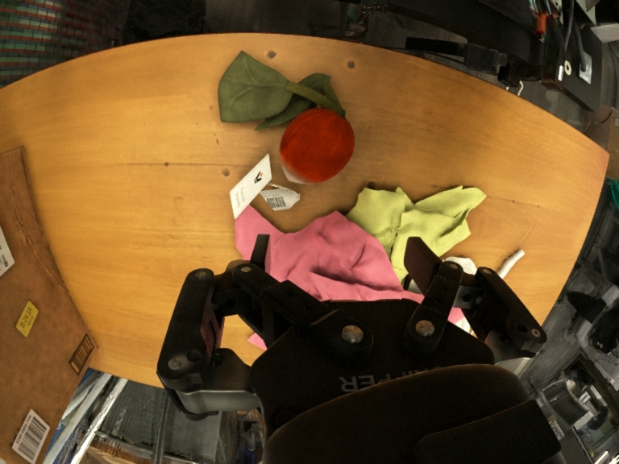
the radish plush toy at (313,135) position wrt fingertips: Left by 1 cm, up by 6 cm and forward by 6 cm.
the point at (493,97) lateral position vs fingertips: Right by 21 cm.
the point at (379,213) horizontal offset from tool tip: Right by 6 cm.
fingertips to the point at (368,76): Right by 5 cm, up by 12 cm and forward by 12 cm.
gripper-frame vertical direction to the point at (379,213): Down.
